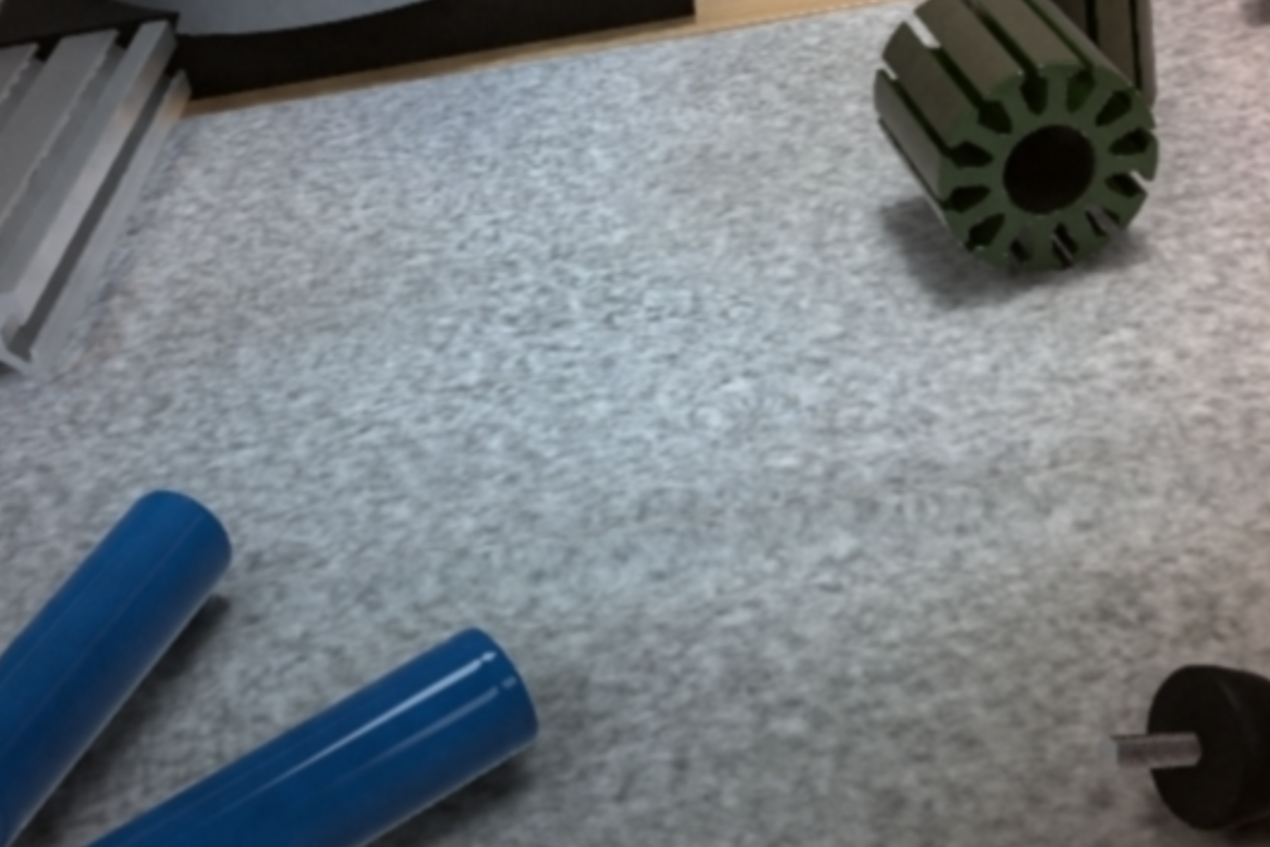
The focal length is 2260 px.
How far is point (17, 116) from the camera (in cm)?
50.3
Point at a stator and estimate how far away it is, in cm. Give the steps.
Location: (955, 123)
Endpoints: (932, 206), (1093, 45)
Size in pixels = sqrt((1093 - 932)^2 + (206 - 45)^2) = 228 px
Actual size ≈ 3.8 cm
Depth = focal length * actual size / size in pixels = 2260 * 3.8 / 228 = 37.7 cm
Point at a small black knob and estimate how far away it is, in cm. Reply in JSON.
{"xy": [1249, 735], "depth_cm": 26.3}
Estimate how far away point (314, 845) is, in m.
0.29
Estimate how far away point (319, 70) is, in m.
0.54
